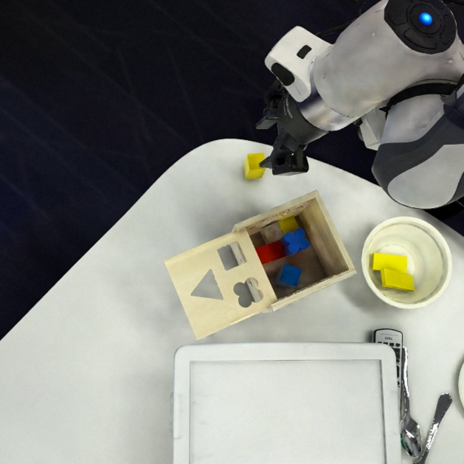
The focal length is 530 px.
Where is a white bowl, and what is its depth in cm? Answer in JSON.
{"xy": [422, 242], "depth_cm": 92.9}
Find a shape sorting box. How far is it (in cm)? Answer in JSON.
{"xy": [327, 265], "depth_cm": 89.2}
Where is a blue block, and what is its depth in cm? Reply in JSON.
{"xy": [290, 277], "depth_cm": 85.4}
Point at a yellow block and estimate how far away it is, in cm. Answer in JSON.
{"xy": [398, 282], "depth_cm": 91.1}
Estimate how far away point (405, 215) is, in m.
0.963
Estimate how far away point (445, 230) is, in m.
0.963
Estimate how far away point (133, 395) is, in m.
0.875
